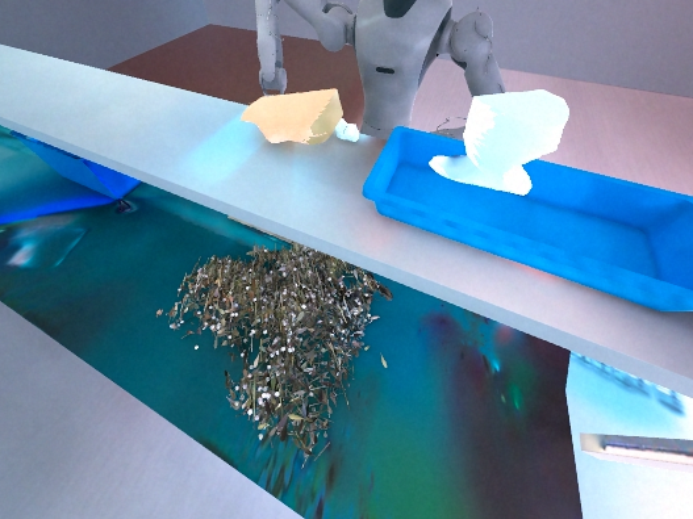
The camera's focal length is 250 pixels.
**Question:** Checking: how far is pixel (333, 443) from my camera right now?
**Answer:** about 26.9 inches

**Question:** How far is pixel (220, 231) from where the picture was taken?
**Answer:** about 38.7 inches

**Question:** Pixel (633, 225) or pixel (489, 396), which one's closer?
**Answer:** pixel (633, 225)

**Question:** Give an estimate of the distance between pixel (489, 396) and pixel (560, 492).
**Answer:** about 8.3 inches

